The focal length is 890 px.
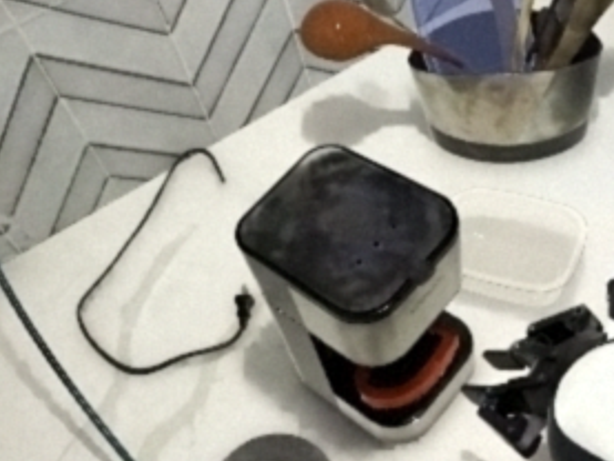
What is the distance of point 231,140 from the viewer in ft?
3.949

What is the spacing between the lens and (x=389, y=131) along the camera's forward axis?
3.771 ft

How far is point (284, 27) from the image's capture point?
1.138 metres

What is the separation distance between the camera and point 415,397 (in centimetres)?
84.4

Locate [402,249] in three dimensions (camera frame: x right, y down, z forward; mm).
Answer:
(77, 15, 720)

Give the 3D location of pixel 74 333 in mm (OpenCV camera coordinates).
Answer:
(-280, 124, 1069)

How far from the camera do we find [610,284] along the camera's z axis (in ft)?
2.017

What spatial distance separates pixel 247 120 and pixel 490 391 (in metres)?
0.602

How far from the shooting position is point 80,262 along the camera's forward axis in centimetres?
113.4

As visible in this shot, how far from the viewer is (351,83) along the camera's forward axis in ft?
3.997

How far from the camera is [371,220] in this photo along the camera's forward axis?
29.29 inches

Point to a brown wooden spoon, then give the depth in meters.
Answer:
[344,21], 0.946 meters

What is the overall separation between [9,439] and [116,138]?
38.4cm
